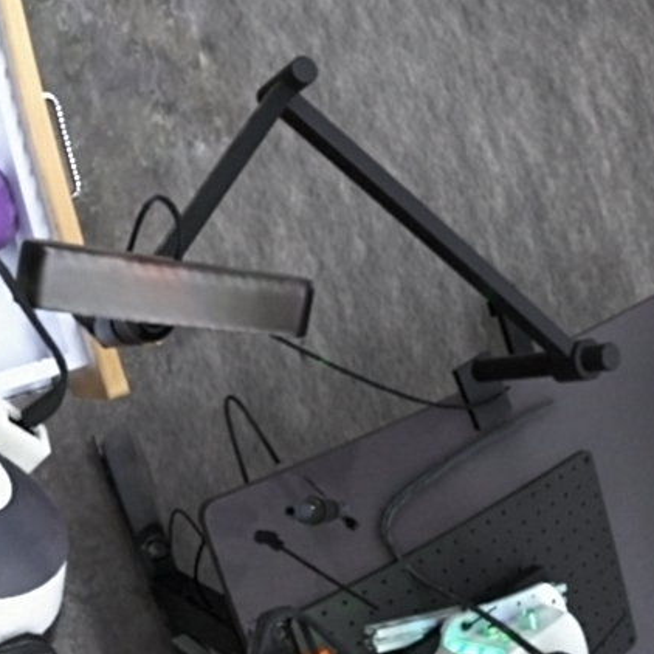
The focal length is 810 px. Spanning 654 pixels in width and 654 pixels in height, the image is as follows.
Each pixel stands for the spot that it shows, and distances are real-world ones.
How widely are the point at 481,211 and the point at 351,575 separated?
1.284 meters

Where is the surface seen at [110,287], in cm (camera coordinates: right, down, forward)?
(-11.1, -1.9, 41.0)

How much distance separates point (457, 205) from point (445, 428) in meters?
1.092

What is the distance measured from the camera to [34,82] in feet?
2.051

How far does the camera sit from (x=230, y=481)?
1573 millimetres

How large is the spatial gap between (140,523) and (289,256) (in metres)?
0.625

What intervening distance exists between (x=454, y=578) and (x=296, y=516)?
1.656 feet

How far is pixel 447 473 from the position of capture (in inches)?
35.85

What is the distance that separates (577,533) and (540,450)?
124 mm

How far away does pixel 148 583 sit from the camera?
4.562 ft

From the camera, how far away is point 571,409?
40.05 inches

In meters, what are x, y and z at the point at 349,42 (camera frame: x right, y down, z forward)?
(0.054, -0.657, 1.807)

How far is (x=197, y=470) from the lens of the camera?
1.542 meters

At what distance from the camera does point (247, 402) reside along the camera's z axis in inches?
63.21

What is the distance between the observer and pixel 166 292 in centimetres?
42.6

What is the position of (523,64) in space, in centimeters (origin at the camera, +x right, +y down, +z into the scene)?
(53.8, -70.1, 208.3)

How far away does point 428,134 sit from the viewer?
1893 millimetres

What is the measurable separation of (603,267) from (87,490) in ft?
4.802
